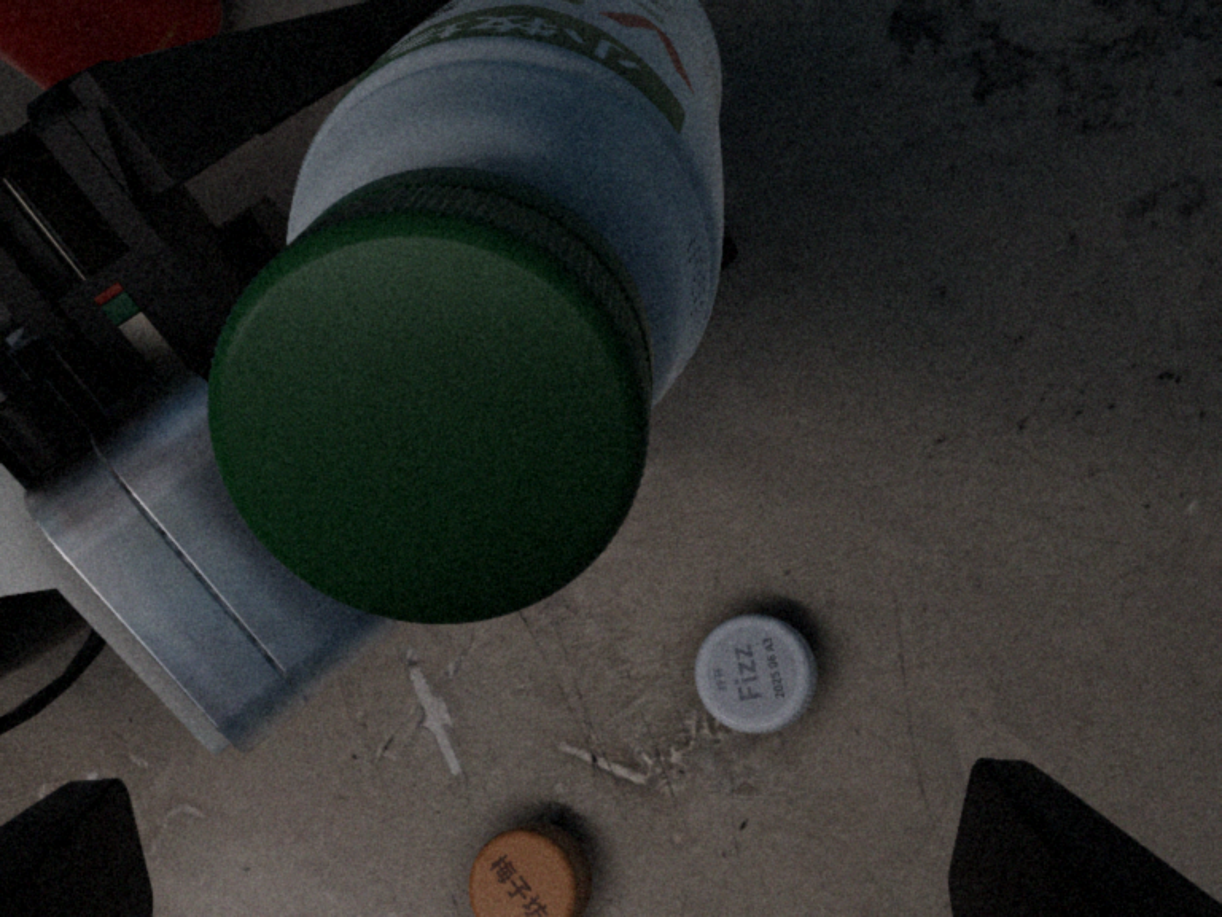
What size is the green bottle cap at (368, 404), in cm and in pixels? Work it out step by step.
Actual size ≈ 3.9 cm
Edge pixels: (206, 404), (650, 404)
Size in pixels = 650 - 206 = 444 px
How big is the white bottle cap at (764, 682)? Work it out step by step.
Actual size ≈ 3.1 cm
Edge pixels: (712, 630), (799, 717)
Size in pixels = √((799 - 712)² + (717 - 630)²) = 123 px
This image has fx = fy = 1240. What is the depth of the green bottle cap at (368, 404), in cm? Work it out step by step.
Depth = focal length · actual size / size in pixels = 1240 · 3.9 / 444 = 10.9 cm
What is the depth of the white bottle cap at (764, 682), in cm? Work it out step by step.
Depth = focal length · actual size / size in pixels = 1240 · 3.1 / 123 = 31.3 cm
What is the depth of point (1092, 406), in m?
0.32
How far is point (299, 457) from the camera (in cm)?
11.1
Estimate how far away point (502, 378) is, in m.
0.11
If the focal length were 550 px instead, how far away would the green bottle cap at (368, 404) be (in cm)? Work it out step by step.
Depth = focal length · actual size / size in pixels = 550 · 3.9 / 444 = 4.8 cm
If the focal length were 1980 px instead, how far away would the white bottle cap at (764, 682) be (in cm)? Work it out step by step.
Depth = focal length · actual size / size in pixels = 1980 · 3.1 / 123 = 49.9 cm
